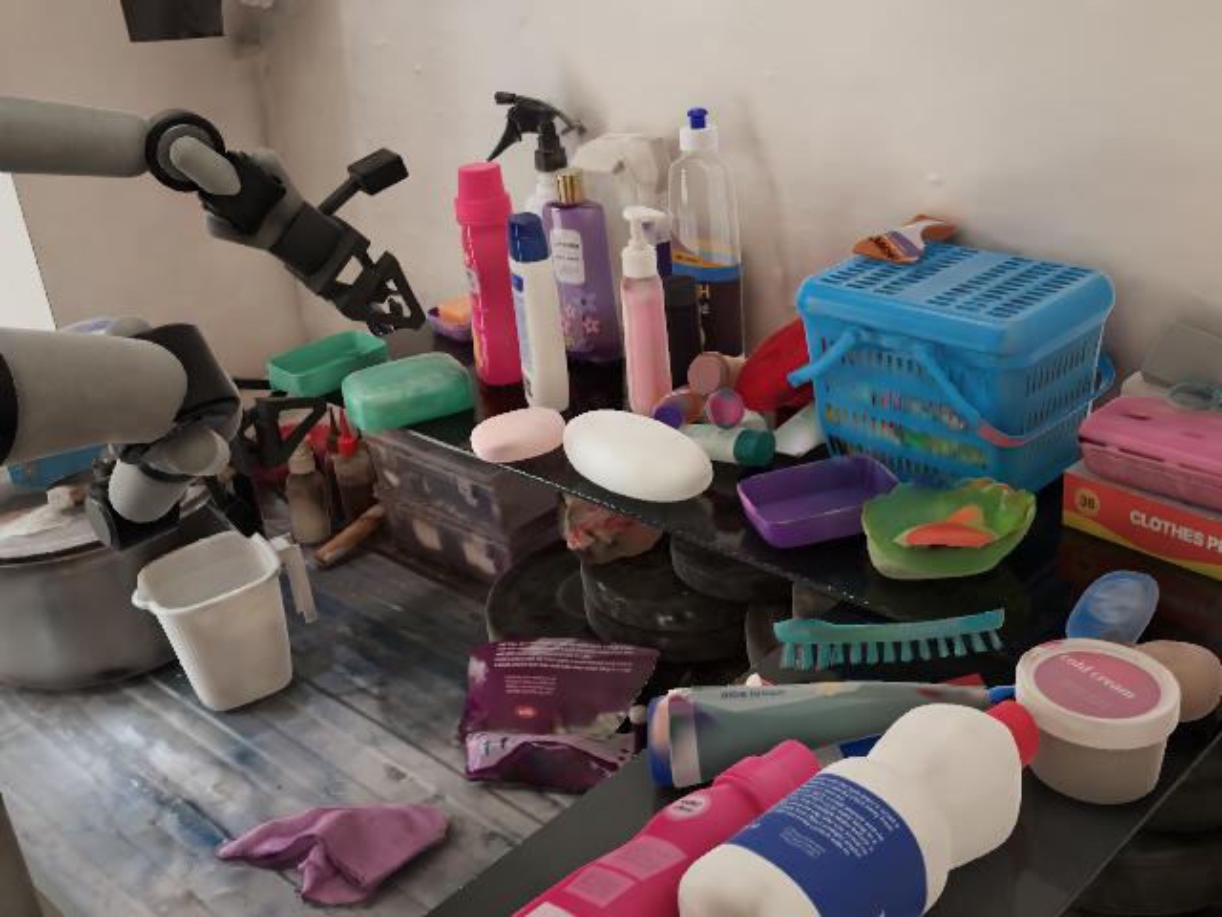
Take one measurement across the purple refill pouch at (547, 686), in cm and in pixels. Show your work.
True size: about 17.5 cm
Edge pixels: (468, 694), (650, 677)
Apparent size = sqrt((650 - 468)^2 + (694 - 677)^2) = 183 px
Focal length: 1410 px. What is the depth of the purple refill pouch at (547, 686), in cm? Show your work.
Distance from the camera = focal length * true size / apparent size = 1410 * 17.5 / 183 = 134.8 cm
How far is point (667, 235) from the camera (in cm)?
134.1
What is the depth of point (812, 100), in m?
1.203
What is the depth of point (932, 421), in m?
1.042
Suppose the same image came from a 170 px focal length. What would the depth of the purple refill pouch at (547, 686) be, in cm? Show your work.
Distance from the camera = focal length * true size / apparent size = 170 * 17.5 / 183 = 16.3 cm
